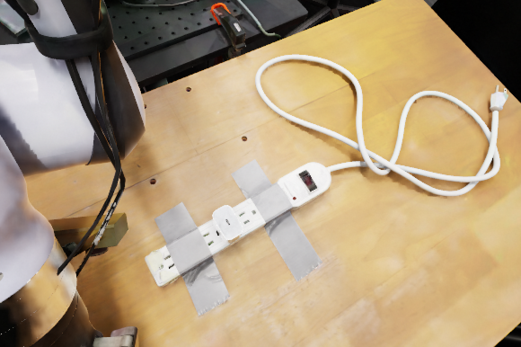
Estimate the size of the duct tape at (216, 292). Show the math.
Real size ~ 14.9 cm
Opposite edges: (169, 209), (215, 306)
Size in pixels = sqrt((215 - 169)**2 + (306 - 209)**2) = 107 px
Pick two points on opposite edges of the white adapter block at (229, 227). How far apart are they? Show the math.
Real size ~ 4.7 cm
Opposite edges: (218, 208), (236, 239)
Size in pixels = sqrt((236 - 218)**2 + (239 - 208)**2) = 36 px
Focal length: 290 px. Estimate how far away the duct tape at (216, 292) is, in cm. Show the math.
Distance = focal length * real size / size in pixels = 290 * 14.9 / 107 = 40.4 cm
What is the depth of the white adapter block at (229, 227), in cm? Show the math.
Distance = focal length * real size / size in pixels = 290 * 4.7 / 36 = 37.9 cm
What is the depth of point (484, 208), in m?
0.48
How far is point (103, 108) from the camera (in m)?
0.18
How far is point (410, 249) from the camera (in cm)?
44.6
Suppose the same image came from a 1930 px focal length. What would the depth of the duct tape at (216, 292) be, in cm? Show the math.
Distance = focal length * real size / size in pixels = 1930 * 14.9 / 107 = 268.8 cm
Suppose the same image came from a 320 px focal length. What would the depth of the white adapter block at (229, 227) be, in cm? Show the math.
Distance = focal length * real size / size in pixels = 320 * 4.7 / 36 = 41.8 cm
